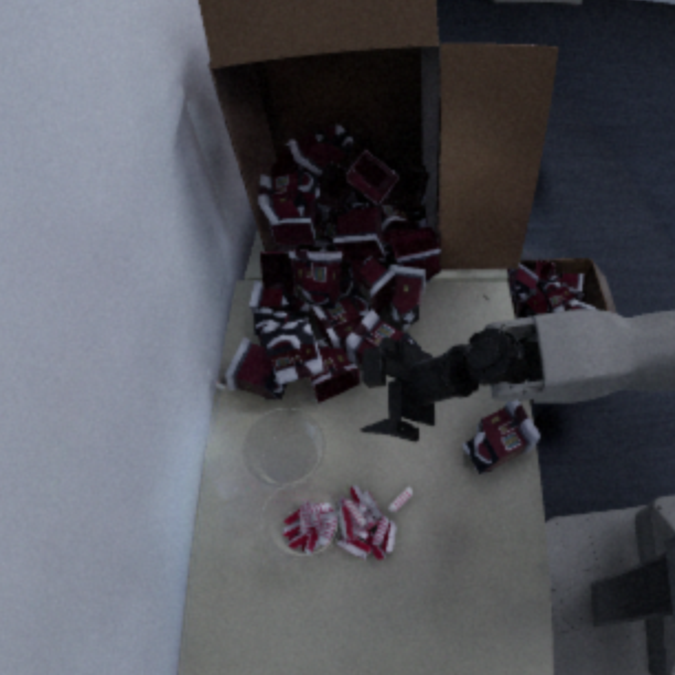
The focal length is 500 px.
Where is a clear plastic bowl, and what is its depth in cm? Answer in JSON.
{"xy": [268, 457], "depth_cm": 87.8}
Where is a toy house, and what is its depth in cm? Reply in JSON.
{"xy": [360, 221], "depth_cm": 99.1}
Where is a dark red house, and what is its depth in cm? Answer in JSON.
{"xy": [510, 440], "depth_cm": 78.7}
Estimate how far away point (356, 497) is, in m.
0.808
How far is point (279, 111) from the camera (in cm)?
106.5
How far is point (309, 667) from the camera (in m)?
0.648
